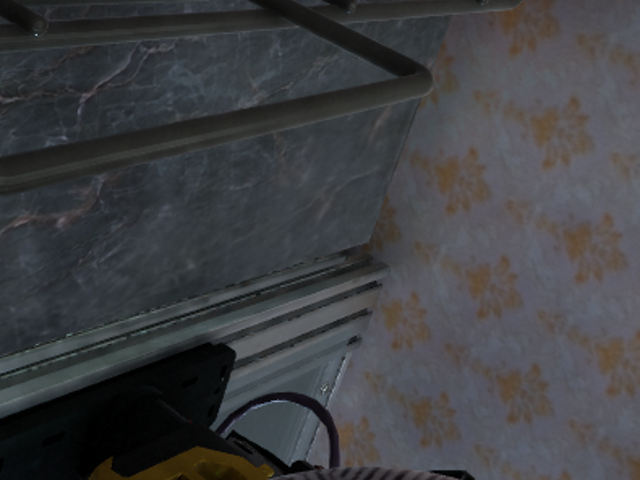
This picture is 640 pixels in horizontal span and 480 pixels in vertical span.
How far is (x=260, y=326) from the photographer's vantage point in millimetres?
673

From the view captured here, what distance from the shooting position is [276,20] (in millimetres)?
236

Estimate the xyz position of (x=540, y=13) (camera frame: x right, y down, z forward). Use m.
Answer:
(0.172, -0.176, 0.684)

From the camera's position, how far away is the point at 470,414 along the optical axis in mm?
778

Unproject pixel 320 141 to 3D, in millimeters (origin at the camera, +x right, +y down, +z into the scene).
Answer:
(0, -66, 598)

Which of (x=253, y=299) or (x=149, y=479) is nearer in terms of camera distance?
(x=149, y=479)

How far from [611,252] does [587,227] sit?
0.087 ft

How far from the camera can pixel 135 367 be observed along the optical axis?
0.55m

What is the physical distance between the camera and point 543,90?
693 millimetres

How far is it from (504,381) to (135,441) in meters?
0.36

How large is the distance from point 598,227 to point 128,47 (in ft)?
1.36

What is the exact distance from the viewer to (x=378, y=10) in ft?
0.90

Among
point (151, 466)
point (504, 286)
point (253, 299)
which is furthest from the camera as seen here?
point (504, 286)

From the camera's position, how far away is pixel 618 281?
0.68 metres

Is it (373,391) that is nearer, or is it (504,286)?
(504,286)

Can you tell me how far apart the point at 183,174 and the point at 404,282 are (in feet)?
1.12

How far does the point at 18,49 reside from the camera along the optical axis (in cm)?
17.7

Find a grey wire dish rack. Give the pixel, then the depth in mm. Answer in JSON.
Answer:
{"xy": [102, 150], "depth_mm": 134}
